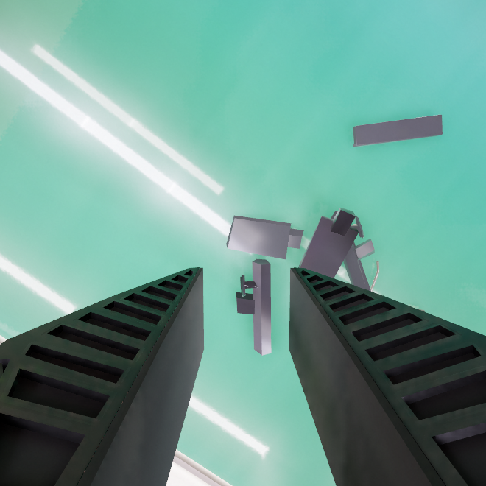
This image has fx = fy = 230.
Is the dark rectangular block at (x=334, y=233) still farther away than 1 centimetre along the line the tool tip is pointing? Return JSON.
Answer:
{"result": true}
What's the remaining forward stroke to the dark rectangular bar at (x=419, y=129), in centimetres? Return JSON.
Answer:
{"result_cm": 3.5}
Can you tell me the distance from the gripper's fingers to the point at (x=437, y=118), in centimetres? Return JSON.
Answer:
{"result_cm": 11.6}
